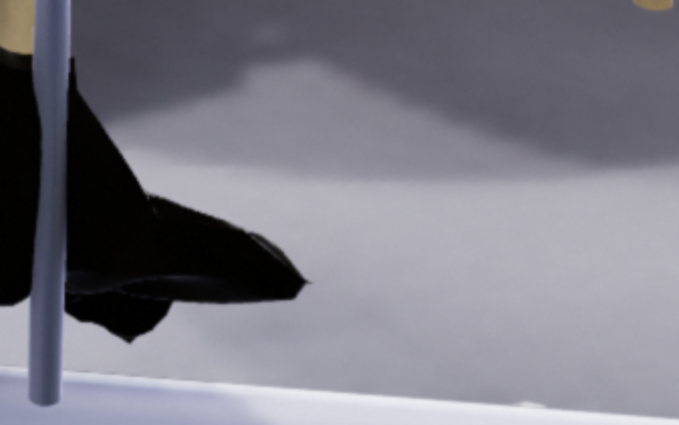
Prompt: How far into the scene is the spot at pixel x=480, y=127, counting from the camera?
Response: 1.70 m.

Prompt: How far from the spot at pixel x=675, y=373 is the spot at pixel x=480, y=127?
Response: 0.28 m.

Prompt: Any idea how far the spot at pixel x=563, y=93 is from the spot at pixel x=244, y=220?
Response: 0.28 m.

Prompt: Depth to the spot at pixel x=675, y=373, please.
Response: 1.47 m.

Prompt: how far is the spot at pixel x=430, y=222 from the spot at pixel x=506, y=160 in real life
Response: 0.10 m.

